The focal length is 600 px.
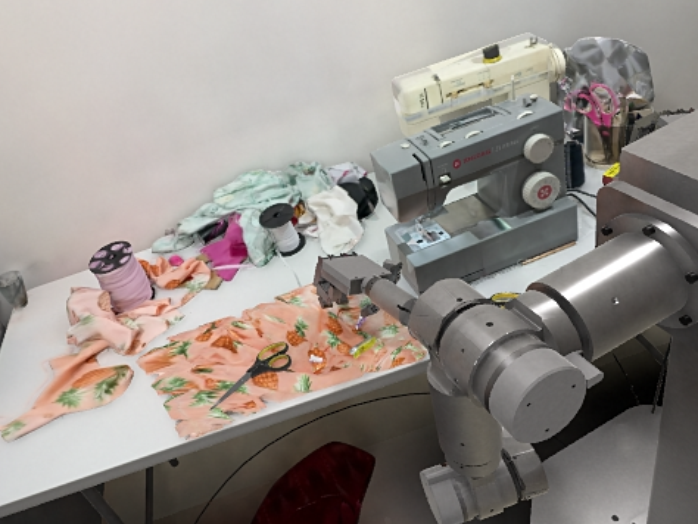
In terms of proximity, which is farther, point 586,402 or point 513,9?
point 586,402

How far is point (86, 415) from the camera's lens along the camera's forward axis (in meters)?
1.240

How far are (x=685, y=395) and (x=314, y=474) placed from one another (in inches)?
41.55

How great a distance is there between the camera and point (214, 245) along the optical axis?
1584mm

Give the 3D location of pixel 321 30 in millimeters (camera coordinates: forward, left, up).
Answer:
(1478, 70, 588)

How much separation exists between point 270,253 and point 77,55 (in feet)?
2.211

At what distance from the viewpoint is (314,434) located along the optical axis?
80.21 inches

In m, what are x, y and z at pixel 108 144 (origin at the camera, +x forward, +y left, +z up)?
(1.491, 0.631, 0.308)

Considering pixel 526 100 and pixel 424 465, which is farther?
pixel 424 465

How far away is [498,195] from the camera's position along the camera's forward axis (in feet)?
4.229

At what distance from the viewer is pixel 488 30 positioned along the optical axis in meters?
1.603

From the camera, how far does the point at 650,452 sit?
1.352m

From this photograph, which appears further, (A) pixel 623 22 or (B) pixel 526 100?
(A) pixel 623 22

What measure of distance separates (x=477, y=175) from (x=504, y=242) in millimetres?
156

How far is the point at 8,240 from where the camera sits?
1.564m

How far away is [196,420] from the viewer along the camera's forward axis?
1152 millimetres

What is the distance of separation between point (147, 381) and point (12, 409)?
331 millimetres
